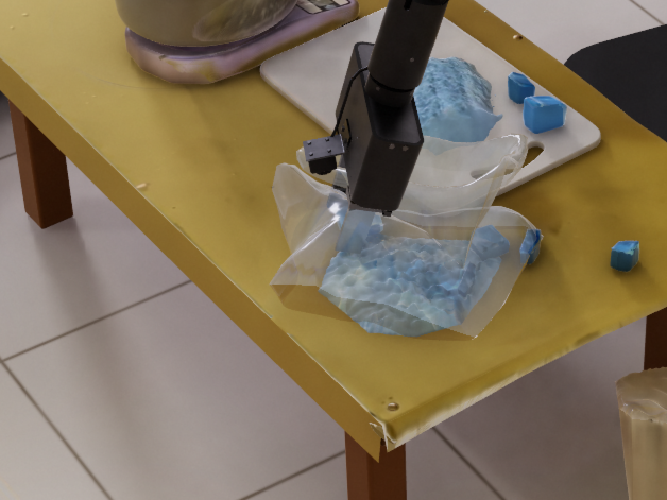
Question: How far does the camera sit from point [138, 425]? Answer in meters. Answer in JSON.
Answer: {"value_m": 2.40}

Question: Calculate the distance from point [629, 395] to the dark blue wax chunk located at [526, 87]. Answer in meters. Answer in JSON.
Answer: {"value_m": 0.35}

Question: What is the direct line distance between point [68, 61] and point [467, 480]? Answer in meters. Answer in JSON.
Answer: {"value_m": 0.57}

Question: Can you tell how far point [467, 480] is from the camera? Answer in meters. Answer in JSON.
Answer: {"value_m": 2.32}

